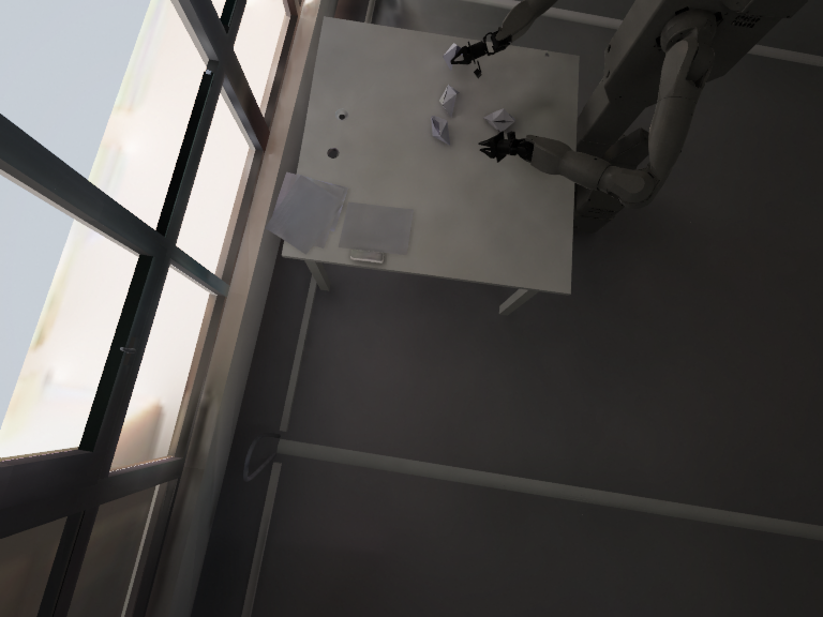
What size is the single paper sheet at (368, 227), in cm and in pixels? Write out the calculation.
Real size ~ 28.6 cm
Edge pixels: (342, 224), (410, 232)
Size in pixels = sqrt((410 - 342)**2 + (232 - 224)**2) = 68 px
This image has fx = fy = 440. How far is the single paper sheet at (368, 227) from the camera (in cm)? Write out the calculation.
Depth = focal length * real size / size in pixels = 440 * 28.6 / 68 = 185.1 cm
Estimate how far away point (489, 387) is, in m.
2.477
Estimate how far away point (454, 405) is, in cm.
244.4
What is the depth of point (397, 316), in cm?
253.5
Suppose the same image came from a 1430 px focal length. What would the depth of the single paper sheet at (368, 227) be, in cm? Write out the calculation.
Depth = focal length * real size / size in pixels = 1430 * 28.6 / 68 = 601.4 cm
